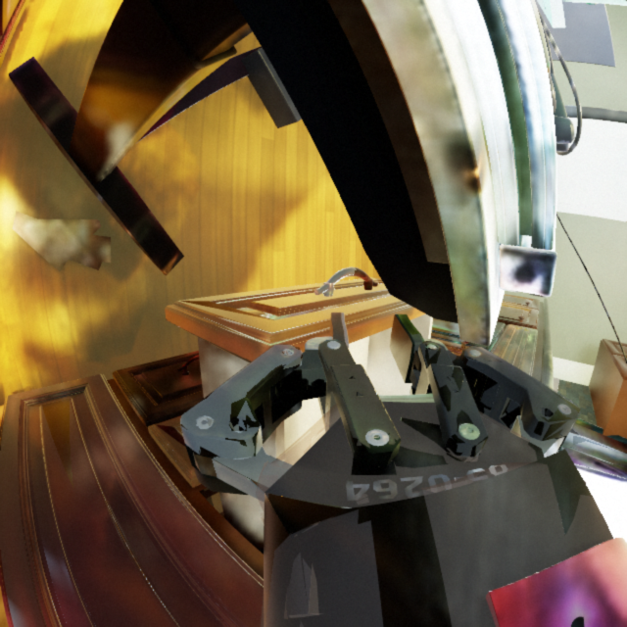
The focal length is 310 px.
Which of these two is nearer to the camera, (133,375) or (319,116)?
(319,116)

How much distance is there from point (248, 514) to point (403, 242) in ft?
1.044

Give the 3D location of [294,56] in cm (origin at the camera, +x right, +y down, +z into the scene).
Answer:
(-1.1, -14.2, 12.9)

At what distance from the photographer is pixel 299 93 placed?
150 mm

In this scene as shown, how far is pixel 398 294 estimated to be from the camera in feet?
0.854

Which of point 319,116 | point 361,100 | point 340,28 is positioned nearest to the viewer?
point 340,28

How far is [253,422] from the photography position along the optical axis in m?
0.081

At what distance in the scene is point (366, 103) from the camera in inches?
5.35

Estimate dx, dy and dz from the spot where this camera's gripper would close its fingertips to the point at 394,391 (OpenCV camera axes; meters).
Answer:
(0.105, 0.120, 0.319)

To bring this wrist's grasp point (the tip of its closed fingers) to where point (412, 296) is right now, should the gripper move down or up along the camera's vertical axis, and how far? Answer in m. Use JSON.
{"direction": "up", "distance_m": 0.023}

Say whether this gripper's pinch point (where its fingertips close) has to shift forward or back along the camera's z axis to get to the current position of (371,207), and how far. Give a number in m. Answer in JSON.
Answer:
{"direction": "forward", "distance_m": 0.026}

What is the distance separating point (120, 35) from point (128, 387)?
575 mm

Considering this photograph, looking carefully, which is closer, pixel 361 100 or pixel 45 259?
pixel 361 100

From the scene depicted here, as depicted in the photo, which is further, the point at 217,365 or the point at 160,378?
the point at 160,378

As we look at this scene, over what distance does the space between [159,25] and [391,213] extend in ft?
0.730

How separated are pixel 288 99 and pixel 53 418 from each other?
95.4cm

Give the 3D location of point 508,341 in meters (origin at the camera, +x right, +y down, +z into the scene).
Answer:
(0.661, 0.094, 0.899)

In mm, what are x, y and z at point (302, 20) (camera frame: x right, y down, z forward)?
(-6, -150, 107)

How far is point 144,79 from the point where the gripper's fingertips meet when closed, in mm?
278

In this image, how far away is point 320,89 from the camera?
14.1 centimetres

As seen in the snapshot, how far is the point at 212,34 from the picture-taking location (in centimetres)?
13.4

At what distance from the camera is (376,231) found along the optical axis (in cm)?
21.5

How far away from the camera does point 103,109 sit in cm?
25.0

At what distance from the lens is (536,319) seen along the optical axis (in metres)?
1.208

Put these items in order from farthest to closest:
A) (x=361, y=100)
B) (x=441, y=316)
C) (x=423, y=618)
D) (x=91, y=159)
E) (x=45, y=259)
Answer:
(x=45, y=259)
(x=91, y=159)
(x=441, y=316)
(x=361, y=100)
(x=423, y=618)

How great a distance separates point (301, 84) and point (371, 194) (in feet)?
0.274

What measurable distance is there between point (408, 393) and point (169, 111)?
0.803 metres
